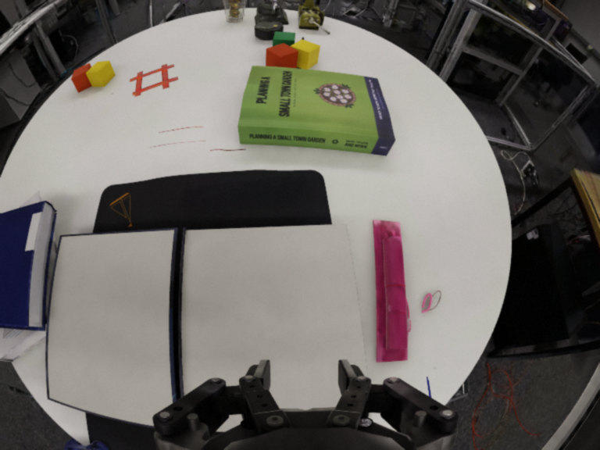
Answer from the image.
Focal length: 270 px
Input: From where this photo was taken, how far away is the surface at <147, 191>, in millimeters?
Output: 374 millimeters
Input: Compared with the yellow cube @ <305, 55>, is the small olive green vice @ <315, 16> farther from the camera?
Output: Yes
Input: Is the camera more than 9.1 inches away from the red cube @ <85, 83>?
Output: Yes
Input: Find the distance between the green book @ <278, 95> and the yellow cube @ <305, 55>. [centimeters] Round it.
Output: 18 centimeters
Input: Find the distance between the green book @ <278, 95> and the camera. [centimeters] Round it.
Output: 42 centimeters
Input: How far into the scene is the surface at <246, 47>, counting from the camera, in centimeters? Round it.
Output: 57 centimeters
